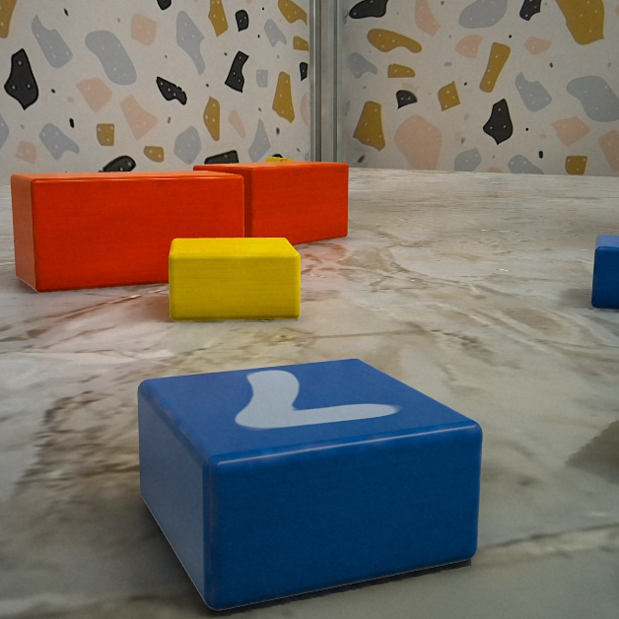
the red block at (126, 208) camera depth - 23.7 cm
nearer of the blue square block at (343, 486) and the small yellow block at (219, 280) - the blue square block
viewer distance to point (448, 582) - 8.6 cm
point (174, 161) depth from viewpoint - 85.3 cm
farther of point (323, 324) and point (525, 505) - point (323, 324)
point (372, 389)-point (229, 302) closer to camera - point (372, 389)
point (595, 288) range from camera - 21.5 cm
